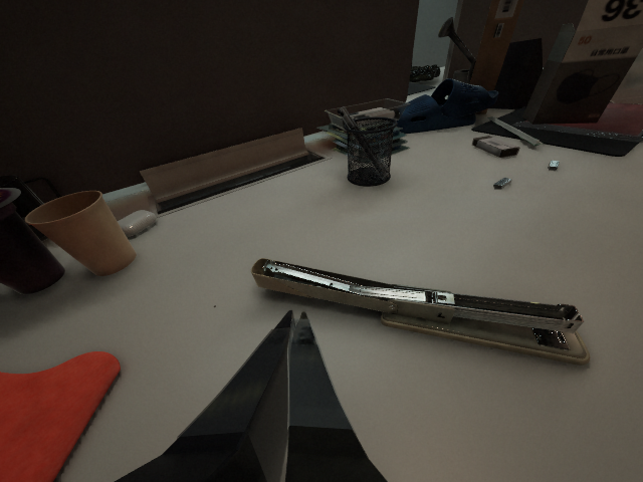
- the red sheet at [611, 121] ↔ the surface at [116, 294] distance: 1.057 metres
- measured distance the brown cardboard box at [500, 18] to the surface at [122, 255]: 0.982 metres
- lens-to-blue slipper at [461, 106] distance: 0.640 metres
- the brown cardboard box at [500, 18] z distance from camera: 0.617 metres
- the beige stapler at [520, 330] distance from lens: 0.206 metres
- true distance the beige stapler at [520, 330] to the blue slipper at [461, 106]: 0.645 metres
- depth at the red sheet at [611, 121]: 0.583 metres
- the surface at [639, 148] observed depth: 0.471 metres
